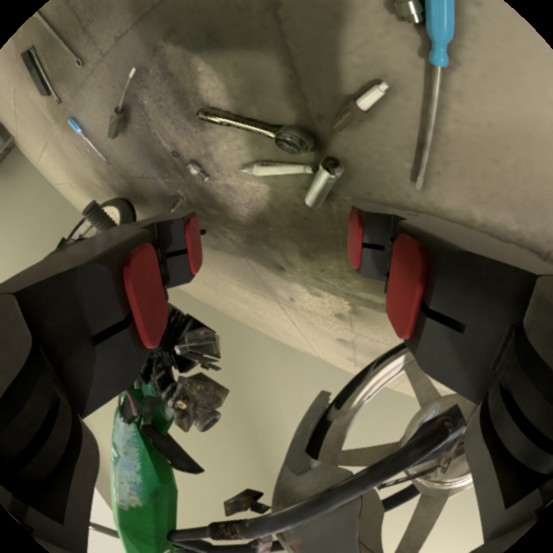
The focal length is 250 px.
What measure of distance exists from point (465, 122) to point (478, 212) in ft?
0.34

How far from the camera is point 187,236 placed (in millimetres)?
129

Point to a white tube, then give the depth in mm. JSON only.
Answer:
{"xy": [278, 170], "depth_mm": 292}

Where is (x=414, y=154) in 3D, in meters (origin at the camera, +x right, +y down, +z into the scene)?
(0.132, -0.117, 0.190)

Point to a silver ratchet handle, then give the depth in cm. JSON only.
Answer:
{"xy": [286, 137], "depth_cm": 22.9}

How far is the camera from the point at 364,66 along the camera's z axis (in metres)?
0.14

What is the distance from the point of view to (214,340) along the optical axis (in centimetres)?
35.4

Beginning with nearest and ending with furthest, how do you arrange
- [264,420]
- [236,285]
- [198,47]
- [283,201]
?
[198,47]
[283,201]
[236,285]
[264,420]

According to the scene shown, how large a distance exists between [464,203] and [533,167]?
0.09 meters

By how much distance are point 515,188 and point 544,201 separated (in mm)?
37

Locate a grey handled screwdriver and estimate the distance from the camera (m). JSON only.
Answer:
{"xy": [113, 125], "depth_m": 0.327}

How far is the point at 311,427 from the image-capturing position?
1.185 feet

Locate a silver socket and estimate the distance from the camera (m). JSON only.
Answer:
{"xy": [314, 193], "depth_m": 0.284}

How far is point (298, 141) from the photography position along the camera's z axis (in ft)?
0.74

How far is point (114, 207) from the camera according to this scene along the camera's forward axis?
73.6 cm

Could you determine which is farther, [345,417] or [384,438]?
[384,438]

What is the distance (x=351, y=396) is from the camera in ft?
1.34

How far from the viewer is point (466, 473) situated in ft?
0.52

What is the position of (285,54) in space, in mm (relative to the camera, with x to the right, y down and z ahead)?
(8, -200, 158)

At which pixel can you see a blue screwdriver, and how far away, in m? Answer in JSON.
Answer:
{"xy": [440, 50], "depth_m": 0.087}

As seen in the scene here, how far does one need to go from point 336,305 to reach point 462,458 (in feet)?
1.62

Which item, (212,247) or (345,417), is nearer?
(345,417)
